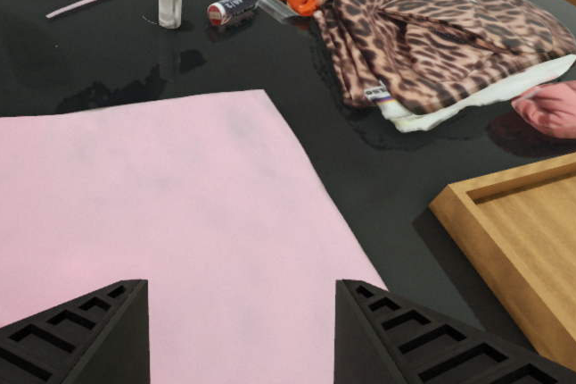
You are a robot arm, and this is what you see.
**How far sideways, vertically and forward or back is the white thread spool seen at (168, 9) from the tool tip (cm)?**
7.3 centimetres left, 15.0 centimetres up, 28.6 centimetres forward

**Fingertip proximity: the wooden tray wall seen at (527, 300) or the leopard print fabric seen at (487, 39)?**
the wooden tray wall

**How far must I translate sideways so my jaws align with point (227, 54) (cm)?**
2.0 centimetres left

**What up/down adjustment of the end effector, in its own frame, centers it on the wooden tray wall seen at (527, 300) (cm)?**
5.5 centimetres down

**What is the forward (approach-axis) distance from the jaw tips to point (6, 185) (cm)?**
around 14.1 centimetres

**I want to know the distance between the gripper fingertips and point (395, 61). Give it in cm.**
around 31.7 centimetres

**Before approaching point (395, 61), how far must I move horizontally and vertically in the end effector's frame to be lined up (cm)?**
12.6 centimetres right, 10.2 centimetres up

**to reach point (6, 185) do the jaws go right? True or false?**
false

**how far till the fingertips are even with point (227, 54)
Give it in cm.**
around 28.9 centimetres

